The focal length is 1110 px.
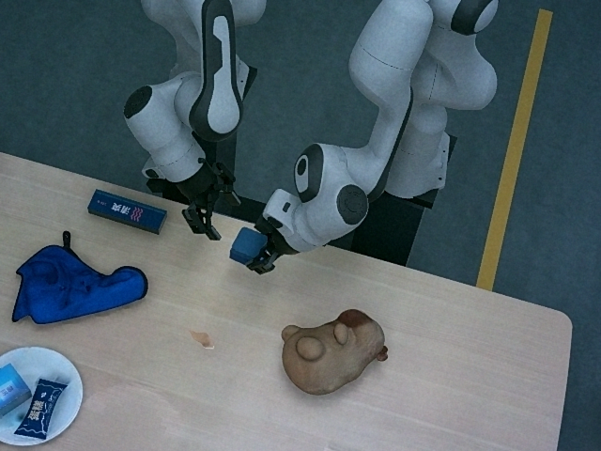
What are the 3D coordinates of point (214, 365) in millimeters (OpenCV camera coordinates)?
(-173, 280, 2238)

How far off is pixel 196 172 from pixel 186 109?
0.145 meters

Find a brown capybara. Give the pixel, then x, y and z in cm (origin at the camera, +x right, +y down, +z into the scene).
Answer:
(323, 370), at (4.4, 27.9, 214.2)

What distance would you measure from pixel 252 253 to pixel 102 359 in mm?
366

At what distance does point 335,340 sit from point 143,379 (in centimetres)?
39.1

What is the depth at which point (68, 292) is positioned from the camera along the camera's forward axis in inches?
89.33

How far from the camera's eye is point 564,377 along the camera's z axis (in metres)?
2.295

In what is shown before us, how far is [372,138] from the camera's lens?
207.8 centimetres

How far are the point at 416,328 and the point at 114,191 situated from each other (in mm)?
722

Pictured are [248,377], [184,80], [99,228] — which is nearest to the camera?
[184,80]

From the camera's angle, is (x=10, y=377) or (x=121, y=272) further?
(x=121, y=272)

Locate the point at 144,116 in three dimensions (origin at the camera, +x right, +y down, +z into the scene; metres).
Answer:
(-0.282, -0.196, 2.009)

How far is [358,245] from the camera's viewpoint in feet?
8.853

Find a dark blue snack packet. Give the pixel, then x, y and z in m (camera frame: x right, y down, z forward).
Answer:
(43, 404), at (-0.491, 0.342, 2.129)

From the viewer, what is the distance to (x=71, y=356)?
7.282 ft

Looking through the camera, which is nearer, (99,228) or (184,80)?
(184,80)

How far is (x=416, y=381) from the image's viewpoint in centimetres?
225.8

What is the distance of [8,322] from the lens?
2.247 metres

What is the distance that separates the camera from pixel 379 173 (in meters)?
2.073

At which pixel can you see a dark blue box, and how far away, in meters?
(139, 218), 2.377 meters
